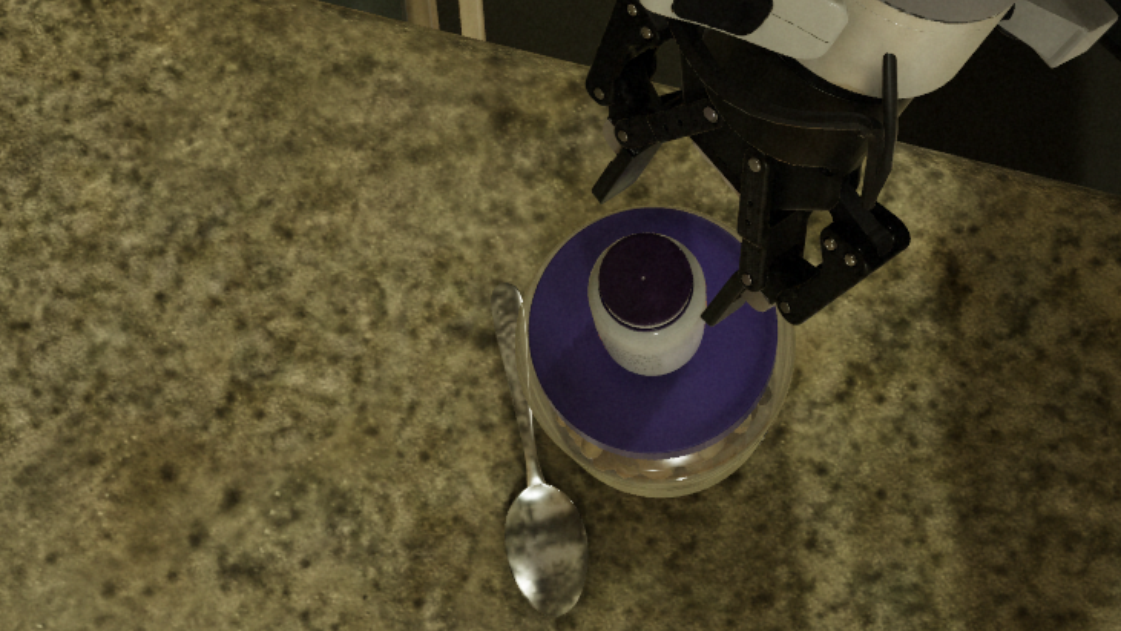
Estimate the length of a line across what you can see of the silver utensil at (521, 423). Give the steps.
Physical size ≈ 17.2 cm
Edges: (495, 288), (560, 615)
Size in the image = √((560 - 495)² + (615 - 288)²) = 333 px
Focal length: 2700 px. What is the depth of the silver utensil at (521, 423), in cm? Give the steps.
Depth = focal length · physical size / size in the image = 2700 · 17.2 / 333 = 139.5 cm
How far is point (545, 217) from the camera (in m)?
1.401
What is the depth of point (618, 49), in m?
1.020
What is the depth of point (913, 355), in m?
1.389
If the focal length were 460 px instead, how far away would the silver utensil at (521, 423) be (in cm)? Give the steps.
Depth = focal length · physical size / size in the image = 460 · 17.2 / 333 = 23.8 cm
